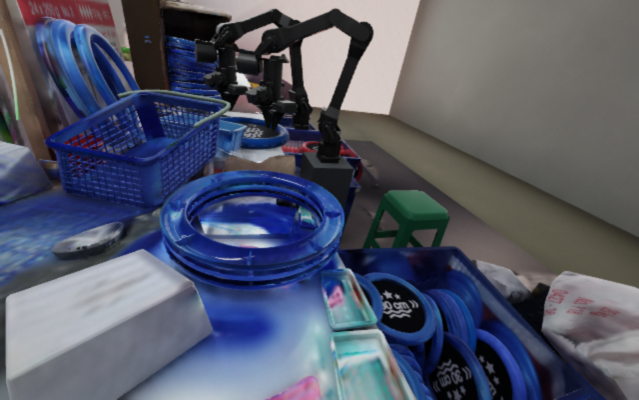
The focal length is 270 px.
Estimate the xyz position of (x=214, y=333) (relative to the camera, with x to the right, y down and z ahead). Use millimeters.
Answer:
(-130, 164, 335)

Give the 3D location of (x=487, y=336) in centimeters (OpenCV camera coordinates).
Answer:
(59.3, 48.0, 95.8)

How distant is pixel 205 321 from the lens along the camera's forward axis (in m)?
0.315

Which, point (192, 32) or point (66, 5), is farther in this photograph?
point (192, 32)

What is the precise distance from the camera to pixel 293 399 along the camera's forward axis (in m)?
0.273

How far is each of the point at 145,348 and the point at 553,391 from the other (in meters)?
1.057

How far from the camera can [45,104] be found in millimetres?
584

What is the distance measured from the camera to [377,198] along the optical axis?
2440 mm

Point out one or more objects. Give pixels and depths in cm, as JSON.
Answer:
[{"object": "green plastic stool", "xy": [418, 205], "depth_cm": 139.5}, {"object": "blue plastic basket", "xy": [154, 173], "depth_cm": 47.5}, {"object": "flat blue ring", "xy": [172, 227], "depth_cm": 41.9}, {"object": "white box", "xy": [136, 304], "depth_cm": 25.6}, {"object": "silvery grey oval disc", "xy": [76, 243], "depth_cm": 39.8}, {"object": "small rectangular container", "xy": [351, 309], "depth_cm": 39.4}]

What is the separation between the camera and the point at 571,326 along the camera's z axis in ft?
3.015

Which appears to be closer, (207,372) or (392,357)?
(207,372)

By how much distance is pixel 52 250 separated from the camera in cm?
38.7

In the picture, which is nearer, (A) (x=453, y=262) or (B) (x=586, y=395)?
(B) (x=586, y=395)

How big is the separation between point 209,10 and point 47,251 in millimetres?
1112

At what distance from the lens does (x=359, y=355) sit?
0.335 metres

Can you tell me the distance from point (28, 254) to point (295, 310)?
39.4 cm

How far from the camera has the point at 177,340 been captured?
29.2 centimetres
